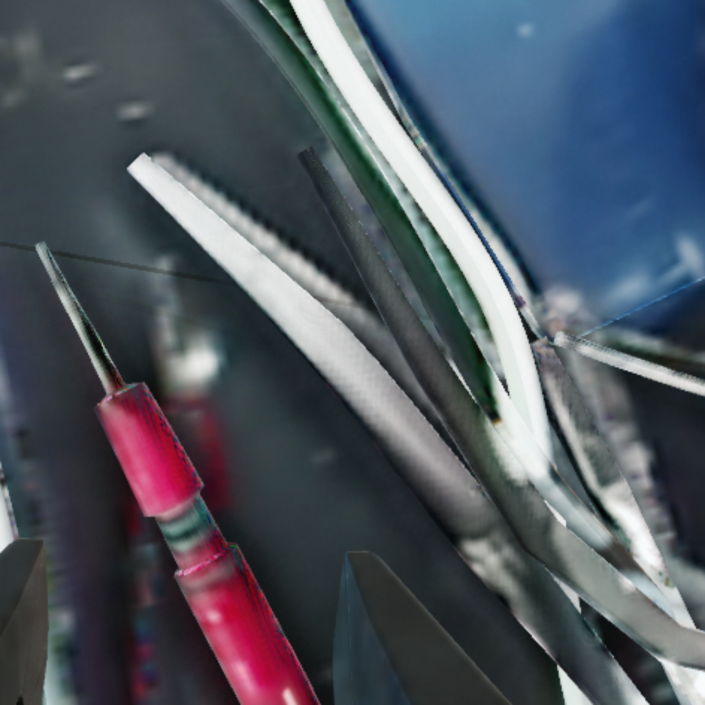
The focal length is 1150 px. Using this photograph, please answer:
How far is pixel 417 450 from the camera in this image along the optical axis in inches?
5.93

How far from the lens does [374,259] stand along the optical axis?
0.499ft

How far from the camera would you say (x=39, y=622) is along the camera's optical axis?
107 mm

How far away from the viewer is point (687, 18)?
18.0cm

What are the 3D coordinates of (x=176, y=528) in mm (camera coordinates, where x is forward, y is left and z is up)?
(136, 21, -21)

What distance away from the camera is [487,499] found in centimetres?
15.2

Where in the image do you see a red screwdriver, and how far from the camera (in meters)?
(156,457), 0.135 meters

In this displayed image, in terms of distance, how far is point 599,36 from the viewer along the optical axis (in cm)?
17.4

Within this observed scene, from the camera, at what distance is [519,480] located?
0.15 metres

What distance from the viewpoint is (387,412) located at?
0.15 meters

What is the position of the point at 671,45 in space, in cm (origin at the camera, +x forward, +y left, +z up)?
(17.8, -4.7, 4.6)
